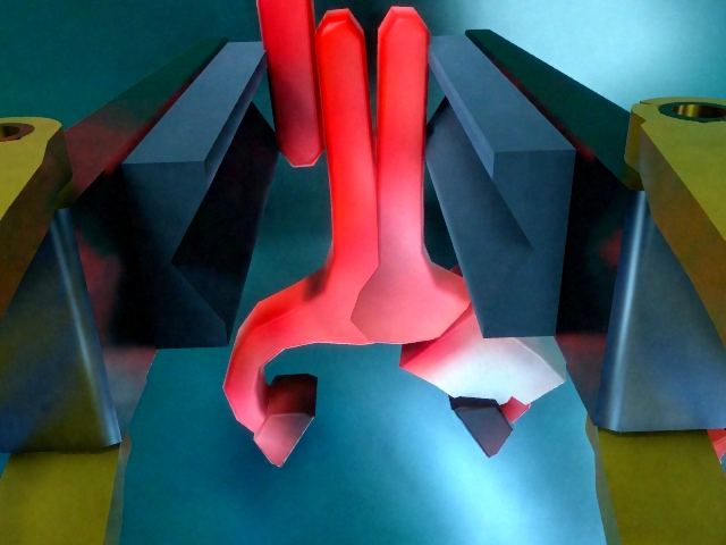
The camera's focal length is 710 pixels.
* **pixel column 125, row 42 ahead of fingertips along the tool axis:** 0.04 metres
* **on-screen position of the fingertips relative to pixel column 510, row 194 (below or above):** above
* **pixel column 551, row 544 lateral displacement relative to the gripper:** right: 0.06 metres
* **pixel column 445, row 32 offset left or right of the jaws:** right: 0.02 metres
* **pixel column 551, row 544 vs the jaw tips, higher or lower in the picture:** lower
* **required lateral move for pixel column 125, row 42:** left
